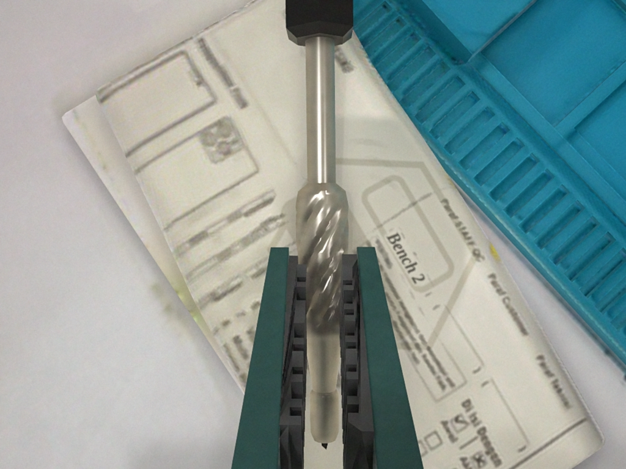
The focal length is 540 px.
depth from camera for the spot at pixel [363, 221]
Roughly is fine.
0.14 metres
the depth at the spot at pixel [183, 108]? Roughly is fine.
0.14 metres
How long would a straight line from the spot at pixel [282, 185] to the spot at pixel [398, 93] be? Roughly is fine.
0.04 metres
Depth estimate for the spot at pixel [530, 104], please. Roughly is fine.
0.16 metres
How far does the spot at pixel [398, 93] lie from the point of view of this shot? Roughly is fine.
0.15 metres
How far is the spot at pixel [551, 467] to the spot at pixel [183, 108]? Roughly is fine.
0.14 metres
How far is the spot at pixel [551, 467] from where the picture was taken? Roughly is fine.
0.14 metres
